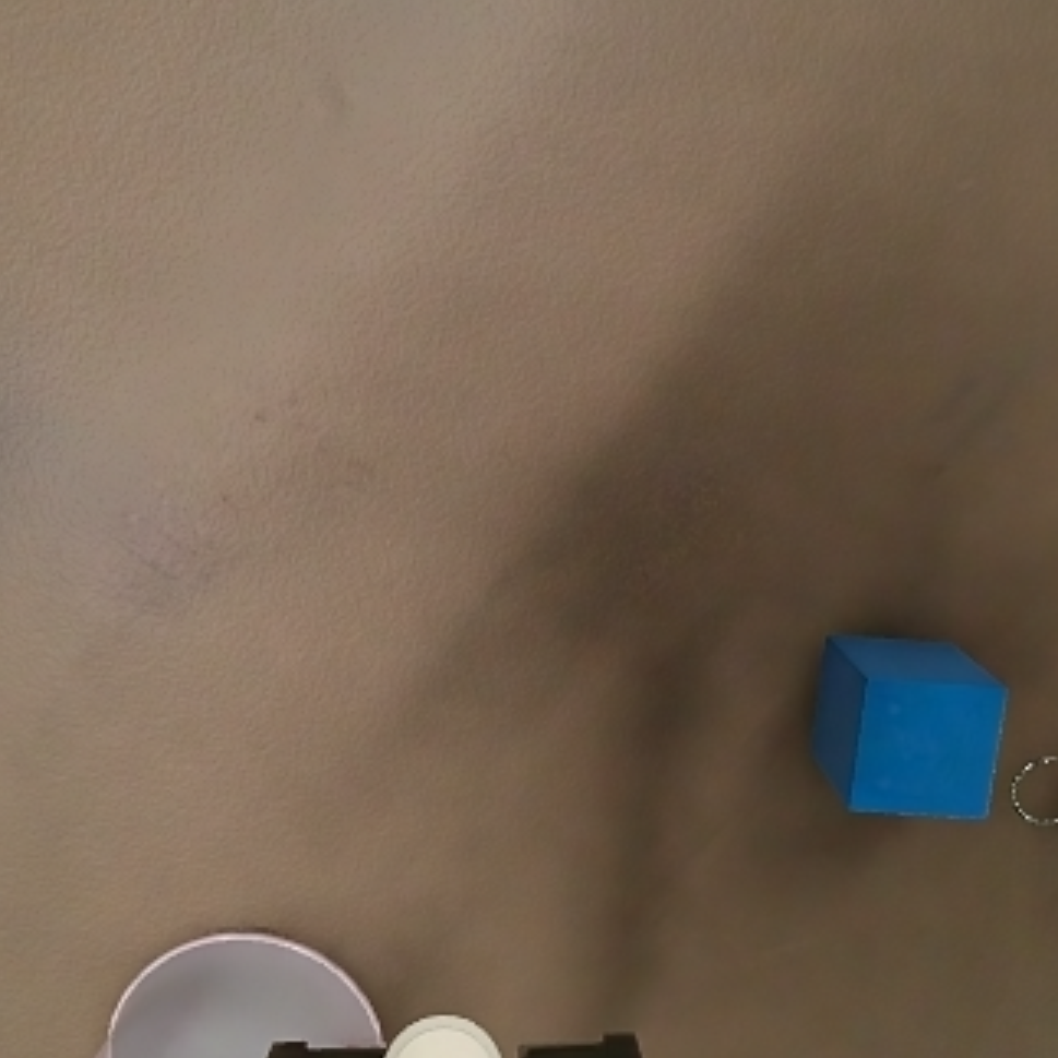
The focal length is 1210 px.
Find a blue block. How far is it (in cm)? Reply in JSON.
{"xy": [899, 738], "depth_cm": 29.5}
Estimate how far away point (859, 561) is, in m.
0.323
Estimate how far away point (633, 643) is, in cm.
32.7
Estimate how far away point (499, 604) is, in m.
0.326
